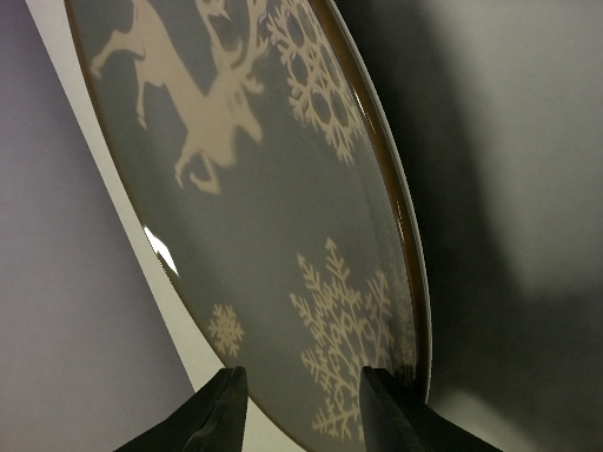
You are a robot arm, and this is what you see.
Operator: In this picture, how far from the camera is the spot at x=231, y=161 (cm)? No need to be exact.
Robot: about 19 centimeters
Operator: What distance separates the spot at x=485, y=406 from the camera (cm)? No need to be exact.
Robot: about 13 centimeters
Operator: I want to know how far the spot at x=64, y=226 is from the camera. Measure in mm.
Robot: about 501 millimeters
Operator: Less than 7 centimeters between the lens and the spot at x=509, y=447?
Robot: no
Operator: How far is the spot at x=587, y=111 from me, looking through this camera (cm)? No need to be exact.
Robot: about 8 centimeters
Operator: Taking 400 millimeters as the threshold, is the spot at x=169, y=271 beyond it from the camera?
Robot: no
